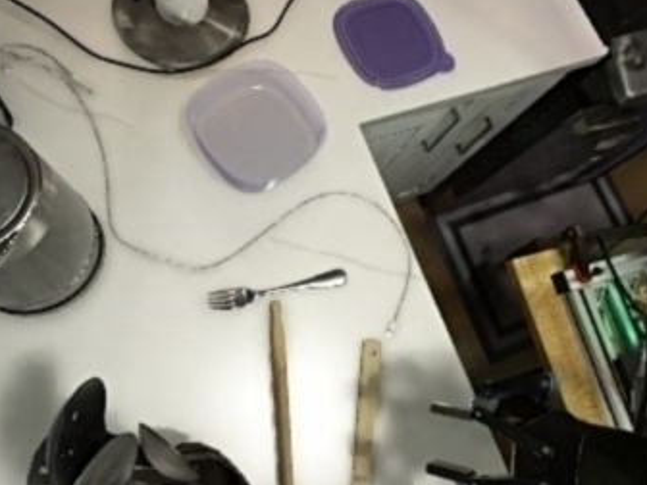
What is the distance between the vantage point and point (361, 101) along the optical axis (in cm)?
81.2

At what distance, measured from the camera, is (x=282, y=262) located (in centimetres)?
72.5

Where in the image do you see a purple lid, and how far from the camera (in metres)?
[384,58], 0.839 metres

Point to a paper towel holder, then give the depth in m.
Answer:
(197, 6), 0.731 m

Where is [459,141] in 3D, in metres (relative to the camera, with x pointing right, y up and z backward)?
(0.316, 0.239, -1.247)

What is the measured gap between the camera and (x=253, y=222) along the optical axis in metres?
0.730

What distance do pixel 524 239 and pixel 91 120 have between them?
152.7cm

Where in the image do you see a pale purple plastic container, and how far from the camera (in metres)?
[257, 110], 0.769 metres

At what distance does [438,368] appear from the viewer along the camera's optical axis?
73.5 cm

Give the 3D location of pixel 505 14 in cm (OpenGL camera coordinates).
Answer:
(31.9, 40.1, -91.7)

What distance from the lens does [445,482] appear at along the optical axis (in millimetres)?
702

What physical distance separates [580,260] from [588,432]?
627 mm

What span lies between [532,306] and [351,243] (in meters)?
0.437

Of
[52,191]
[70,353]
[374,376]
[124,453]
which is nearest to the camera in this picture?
[124,453]

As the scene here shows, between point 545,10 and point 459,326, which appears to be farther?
point 459,326

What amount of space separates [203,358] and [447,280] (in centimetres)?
122.2

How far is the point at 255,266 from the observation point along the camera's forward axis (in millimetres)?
716

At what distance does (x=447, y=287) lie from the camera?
5.778 feet

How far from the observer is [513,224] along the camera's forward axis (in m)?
1.865

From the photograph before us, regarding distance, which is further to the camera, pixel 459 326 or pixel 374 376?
pixel 459 326
